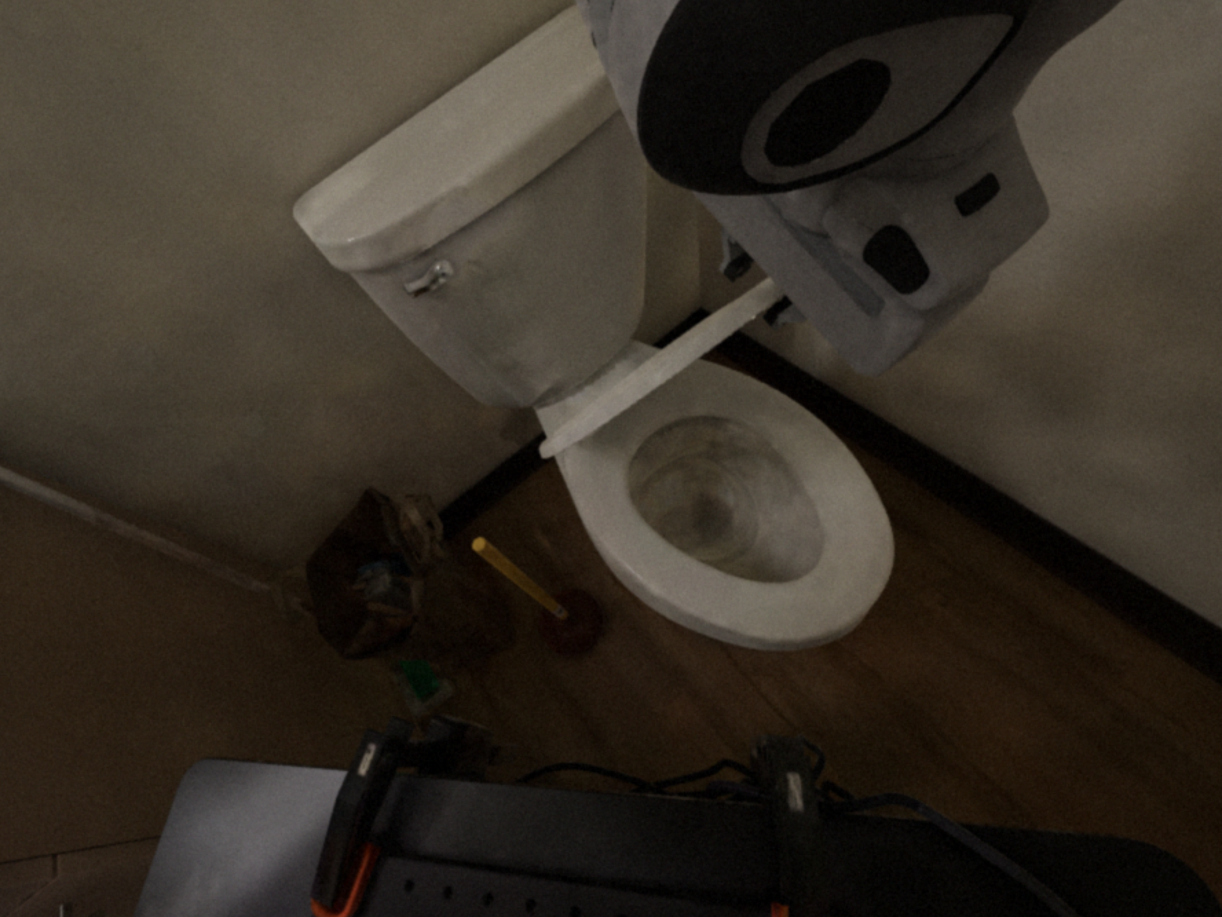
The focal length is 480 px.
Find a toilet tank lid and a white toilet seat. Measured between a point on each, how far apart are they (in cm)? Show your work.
Toilet tank lid: at (399, 181), depth ~ 54.5 cm
White toilet seat: at (769, 415), depth ~ 70.2 cm
Gap across the image ~ 55.0 cm
Depth gap = 70.2 - 54.5 = 15.7 cm
Distance = sqrt(gap across the image**2 + depth gap**2) = sqrt(55.0**2 + 15.7**2) = 57.2 cm
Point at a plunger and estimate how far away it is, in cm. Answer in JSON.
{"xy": [582, 616], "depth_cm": 104.8}
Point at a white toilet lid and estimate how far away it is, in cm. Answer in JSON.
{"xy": [721, 321], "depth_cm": 33.8}
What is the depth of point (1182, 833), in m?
0.695
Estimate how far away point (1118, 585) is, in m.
0.793
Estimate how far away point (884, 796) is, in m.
0.236
